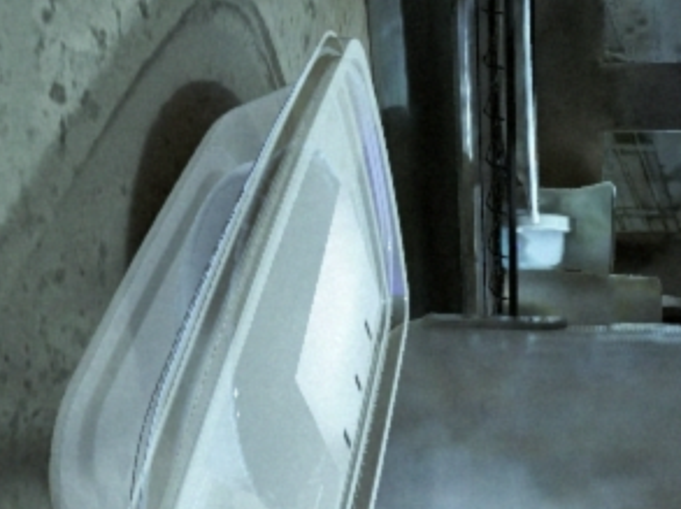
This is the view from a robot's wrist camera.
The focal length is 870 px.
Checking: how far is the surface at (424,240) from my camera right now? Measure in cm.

I'd say 75 cm.

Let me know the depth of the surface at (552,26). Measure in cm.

Approximately 86 cm.

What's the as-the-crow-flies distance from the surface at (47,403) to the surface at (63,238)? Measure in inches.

Just about 2 in.

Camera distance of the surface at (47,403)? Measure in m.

0.24 m or so.

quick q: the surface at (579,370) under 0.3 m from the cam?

No.

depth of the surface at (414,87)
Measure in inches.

About 28 in.

